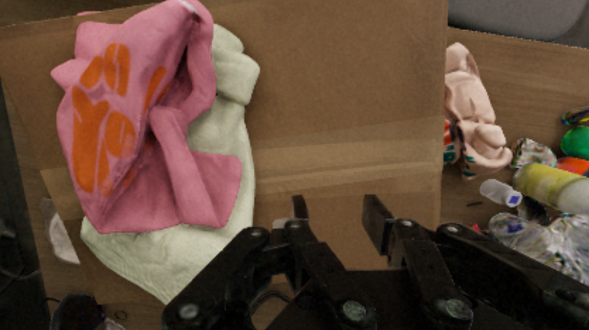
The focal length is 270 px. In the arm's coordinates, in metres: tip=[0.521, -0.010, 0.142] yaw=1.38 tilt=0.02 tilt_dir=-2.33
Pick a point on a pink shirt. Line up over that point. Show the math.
Pink shirt: at (106, 147)
Where the gripper would land: (314, 157)
Error right in the picture ≈ -0.181 m
Error up in the picture ≈ 0.032 m
Picture right, in the arm's axes = (cos(yaw), sin(yaw)) = (cos(1.38), sin(1.38)) = (0.190, 0.982)
Picture up, in the arm's axes = (-sin(yaw), cos(yaw)) = (-0.982, 0.190)
Move = error right × picture right + error up × picture up = -0.181 × (0.190, 0.982) + 0.032 × (-0.982, 0.190) = (-0.066, -0.172) m
Goal = tip + move = (0.521, -0.010) + (-0.066, -0.172) = (0.455, -0.182) m
Distance to move = √((-0.066)² + (-0.172)²) = 0.184 m
Lined up before moving (within 0.02 m)? 0.184 ≥ 0.02, so no
